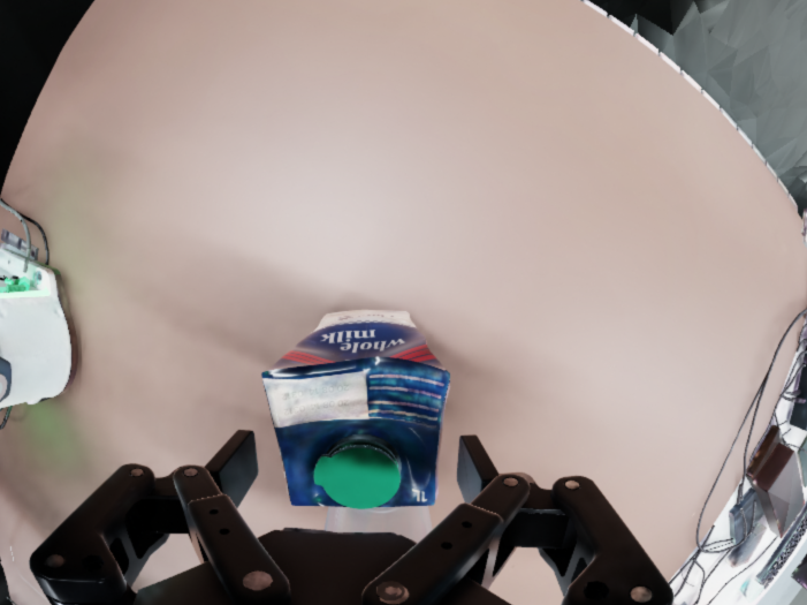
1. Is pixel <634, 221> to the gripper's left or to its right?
Right.
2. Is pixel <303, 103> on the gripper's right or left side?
Left.
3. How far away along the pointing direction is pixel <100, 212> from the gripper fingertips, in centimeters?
~17.7 centimeters.
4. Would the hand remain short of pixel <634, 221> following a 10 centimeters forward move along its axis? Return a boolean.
True
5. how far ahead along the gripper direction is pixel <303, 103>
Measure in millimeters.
~177 millimeters.
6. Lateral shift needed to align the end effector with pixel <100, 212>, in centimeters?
Left: 30.1 centimeters.
